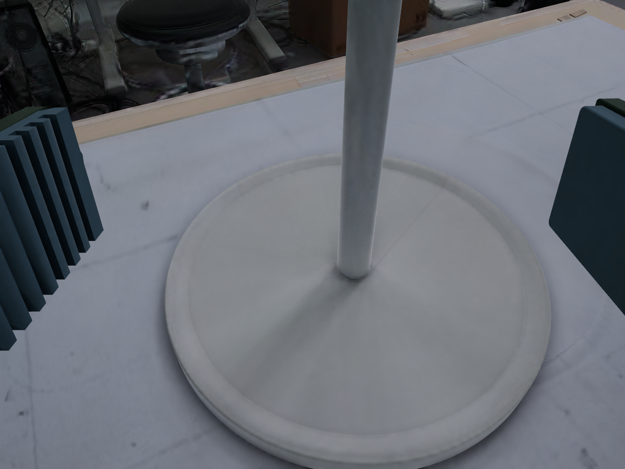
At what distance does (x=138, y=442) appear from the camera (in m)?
0.207

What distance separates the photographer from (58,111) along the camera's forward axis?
7.6 cm

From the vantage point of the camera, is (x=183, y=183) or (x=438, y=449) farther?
(x=183, y=183)

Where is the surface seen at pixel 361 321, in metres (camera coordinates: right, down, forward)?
(0.025, 0.044, 0.235)

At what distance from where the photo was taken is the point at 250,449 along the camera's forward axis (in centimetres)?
20.4

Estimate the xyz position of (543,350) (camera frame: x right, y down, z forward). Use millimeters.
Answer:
(110, 55, 220)

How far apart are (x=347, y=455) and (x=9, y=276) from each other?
0.162 meters

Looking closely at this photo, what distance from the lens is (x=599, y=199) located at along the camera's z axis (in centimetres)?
7.1

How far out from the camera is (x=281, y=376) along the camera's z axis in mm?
215

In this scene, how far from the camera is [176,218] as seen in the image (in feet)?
0.998

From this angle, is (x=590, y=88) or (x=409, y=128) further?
(x=590, y=88)

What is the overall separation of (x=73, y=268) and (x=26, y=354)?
0.057m

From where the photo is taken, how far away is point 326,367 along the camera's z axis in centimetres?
21.8

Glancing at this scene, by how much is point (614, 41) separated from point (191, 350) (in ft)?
1.674

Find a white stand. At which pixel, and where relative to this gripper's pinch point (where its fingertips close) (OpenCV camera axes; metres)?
(262, 301), offset (-0.028, 0.047, 0.162)

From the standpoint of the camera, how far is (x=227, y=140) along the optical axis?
363mm

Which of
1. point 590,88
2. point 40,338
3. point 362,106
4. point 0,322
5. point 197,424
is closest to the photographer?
point 0,322

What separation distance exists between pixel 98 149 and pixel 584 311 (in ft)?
1.144
